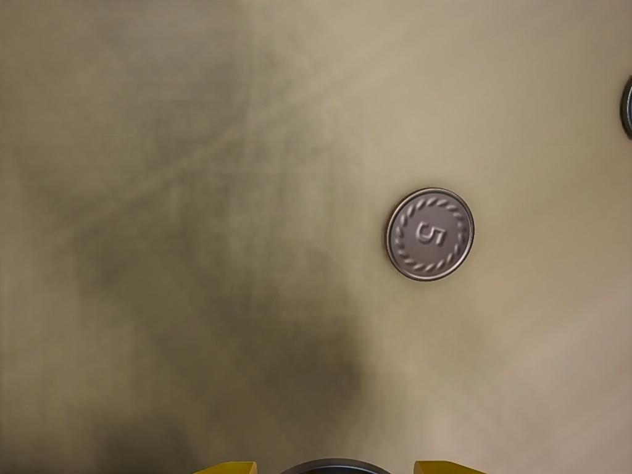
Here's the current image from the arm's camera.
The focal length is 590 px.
<question>Please estimate how far point x=578, y=232 lies from the coin @ x=411, y=239.
A: 1 in
B: 2 in</question>
<answer>B</answer>
<question>For my depth test, please say which of point x=532, y=211 and point x=98, y=175 is the farther object.
A: point x=532, y=211
B: point x=98, y=175</question>
<answer>A</answer>
<question>How far is point x=360, y=310 from me, looking through this camera?
A: 9 in
B: 6 in</question>
<answer>B</answer>
<question>Distance of point x=153, y=16 from the lens?</question>
<answer>5 in</answer>
